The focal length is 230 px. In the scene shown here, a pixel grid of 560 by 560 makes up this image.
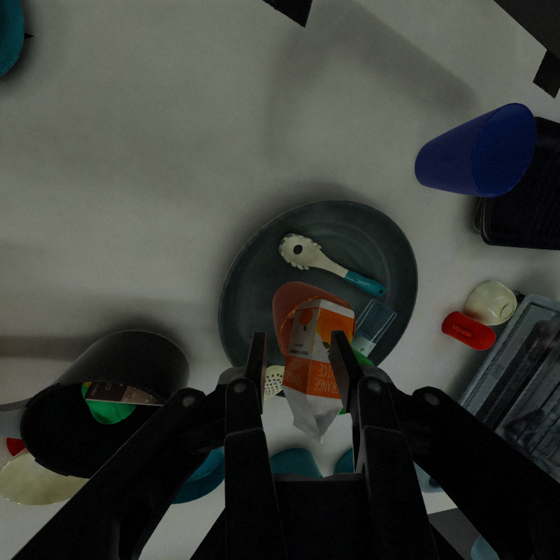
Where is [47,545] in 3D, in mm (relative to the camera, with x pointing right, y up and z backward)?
(-50, -57, -49)

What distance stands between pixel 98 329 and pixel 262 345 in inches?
8.84

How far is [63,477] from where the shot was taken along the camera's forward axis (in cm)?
26.7

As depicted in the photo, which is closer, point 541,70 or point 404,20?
point 404,20

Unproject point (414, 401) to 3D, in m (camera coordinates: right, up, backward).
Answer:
(0.049, -0.044, -0.084)

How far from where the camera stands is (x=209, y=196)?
0.764ft

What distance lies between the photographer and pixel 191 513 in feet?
1.229

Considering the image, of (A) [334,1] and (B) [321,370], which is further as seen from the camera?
(A) [334,1]

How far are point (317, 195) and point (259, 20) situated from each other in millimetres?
154

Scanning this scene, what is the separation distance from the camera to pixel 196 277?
0.837 feet

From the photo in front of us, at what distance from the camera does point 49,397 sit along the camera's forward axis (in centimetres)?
19.8

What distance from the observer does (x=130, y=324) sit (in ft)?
0.828

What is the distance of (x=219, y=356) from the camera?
295 mm

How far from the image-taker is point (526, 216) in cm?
35.4

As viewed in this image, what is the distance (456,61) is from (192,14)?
27.5 cm

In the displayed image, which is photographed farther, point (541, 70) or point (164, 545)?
point (164, 545)

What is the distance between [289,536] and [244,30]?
31.0 cm
